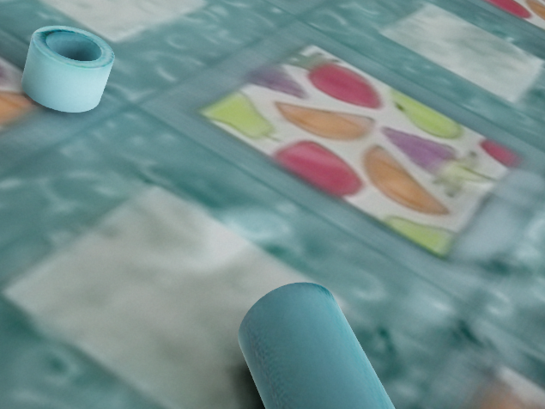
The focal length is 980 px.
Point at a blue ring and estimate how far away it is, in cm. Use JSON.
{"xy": [60, 77], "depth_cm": 24.6}
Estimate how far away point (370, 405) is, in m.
0.167
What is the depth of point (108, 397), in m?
0.179
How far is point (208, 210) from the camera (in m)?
0.238
